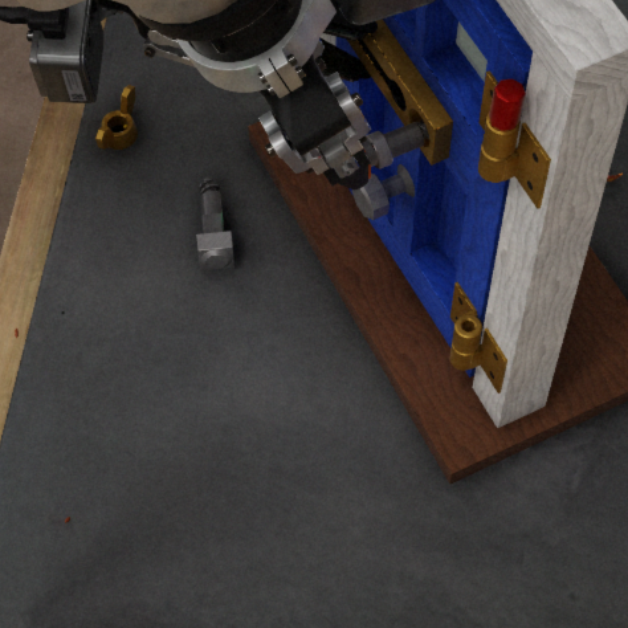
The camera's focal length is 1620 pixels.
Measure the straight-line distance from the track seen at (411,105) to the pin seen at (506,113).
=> around 10.8 centimetres
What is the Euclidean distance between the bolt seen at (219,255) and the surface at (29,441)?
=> around 15.0 centimetres
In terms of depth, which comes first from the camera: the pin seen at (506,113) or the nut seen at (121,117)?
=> the pin
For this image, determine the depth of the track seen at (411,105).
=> around 75.5 centimetres
